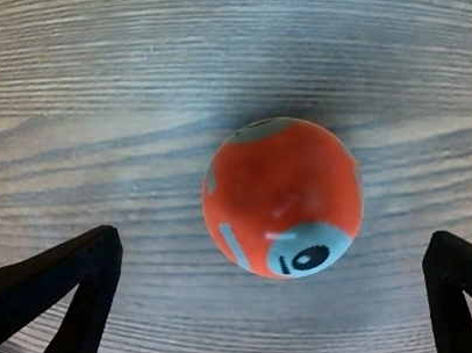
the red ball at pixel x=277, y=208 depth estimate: 10 cm
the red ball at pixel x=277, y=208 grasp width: 5 cm
